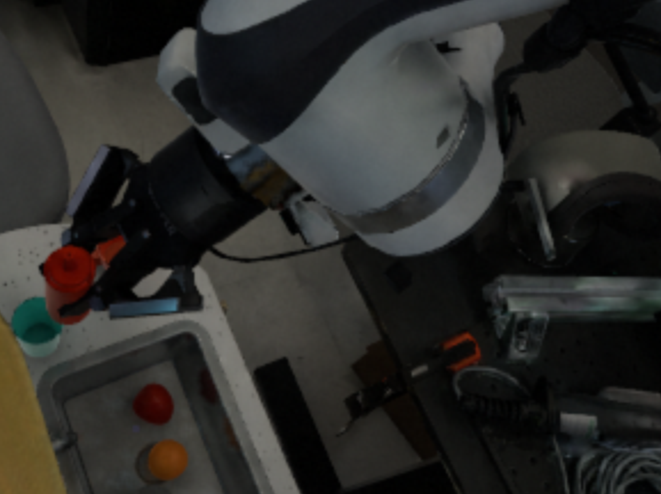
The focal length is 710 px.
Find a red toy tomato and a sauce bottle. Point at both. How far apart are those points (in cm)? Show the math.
Red toy tomato: pixel (152, 401), depth ≈ 78.4 cm
Sauce bottle: pixel (67, 268), depth ≈ 48.0 cm
Difference in the image plane ≈ 17.9 cm
Depth difference = 78.4 - 48.0 = 30.4 cm
Straight-line distance = sqrt(difference in the image plane^2 + depth difference^2) = sqrt(17.9^2 + 30.4^2) = 35.3 cm
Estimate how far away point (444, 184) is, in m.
0.34
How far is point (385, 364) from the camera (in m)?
1.31
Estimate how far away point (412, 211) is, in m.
0.34
